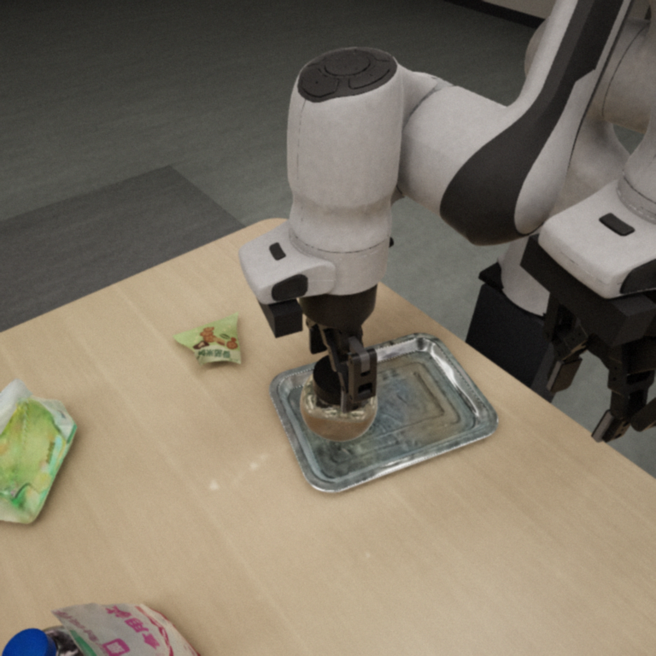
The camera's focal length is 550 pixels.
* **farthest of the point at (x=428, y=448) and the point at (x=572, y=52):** The point at (x=428, y=448)
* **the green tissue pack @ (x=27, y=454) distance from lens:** 57.1 cm
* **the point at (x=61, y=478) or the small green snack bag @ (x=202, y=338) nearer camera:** The point at (x=61, y=478)
